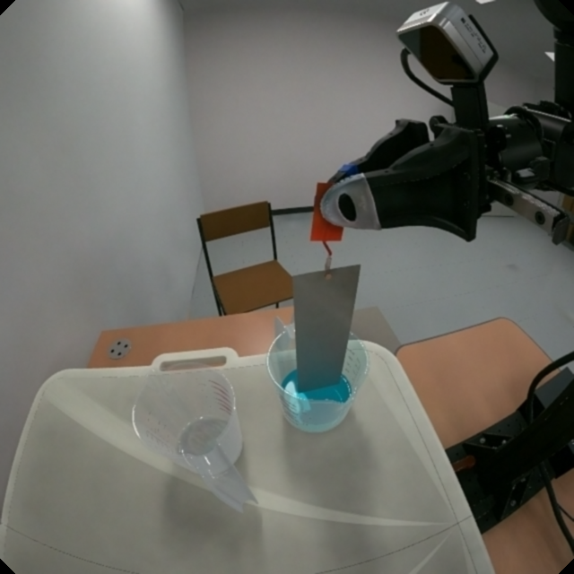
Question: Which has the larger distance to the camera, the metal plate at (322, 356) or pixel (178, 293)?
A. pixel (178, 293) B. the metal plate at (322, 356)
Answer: A

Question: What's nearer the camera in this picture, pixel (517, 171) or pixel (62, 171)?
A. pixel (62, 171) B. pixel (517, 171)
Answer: B

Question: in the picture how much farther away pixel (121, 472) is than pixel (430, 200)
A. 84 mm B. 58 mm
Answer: A

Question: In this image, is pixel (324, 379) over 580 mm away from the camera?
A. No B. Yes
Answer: A

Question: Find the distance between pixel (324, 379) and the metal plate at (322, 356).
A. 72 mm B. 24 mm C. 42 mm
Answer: C

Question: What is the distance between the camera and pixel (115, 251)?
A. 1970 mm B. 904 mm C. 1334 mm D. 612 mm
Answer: B

